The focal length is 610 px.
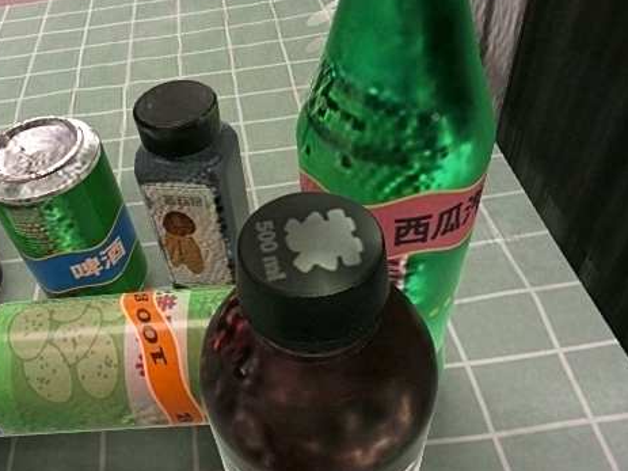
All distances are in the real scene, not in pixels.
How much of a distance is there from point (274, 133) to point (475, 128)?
28.8 cm

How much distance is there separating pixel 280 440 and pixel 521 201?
29.9 cm

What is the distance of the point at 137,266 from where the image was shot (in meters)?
0.330

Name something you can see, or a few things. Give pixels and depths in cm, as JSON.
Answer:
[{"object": "green beer can", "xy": [80, 211], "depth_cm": 27.5}]

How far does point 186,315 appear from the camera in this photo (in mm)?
259

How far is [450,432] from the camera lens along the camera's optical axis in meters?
0.291

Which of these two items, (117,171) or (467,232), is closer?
(467,232)

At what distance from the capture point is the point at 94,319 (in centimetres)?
25.9

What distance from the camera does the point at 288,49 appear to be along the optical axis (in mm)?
527

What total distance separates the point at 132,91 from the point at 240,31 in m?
0.122

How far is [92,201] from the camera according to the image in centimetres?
27.9

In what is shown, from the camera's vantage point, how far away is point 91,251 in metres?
0.293

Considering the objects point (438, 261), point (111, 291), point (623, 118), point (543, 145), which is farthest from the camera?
point (543, 145)

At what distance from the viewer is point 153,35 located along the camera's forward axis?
55.5 centimetres

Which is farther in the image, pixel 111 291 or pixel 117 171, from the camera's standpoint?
pixel 117 171

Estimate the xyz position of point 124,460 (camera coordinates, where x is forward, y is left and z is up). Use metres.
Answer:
(0.283, 0.091, -0.108)

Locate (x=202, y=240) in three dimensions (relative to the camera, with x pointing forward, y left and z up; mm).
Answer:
(307, 57, -3)

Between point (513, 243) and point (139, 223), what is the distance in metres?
0.232
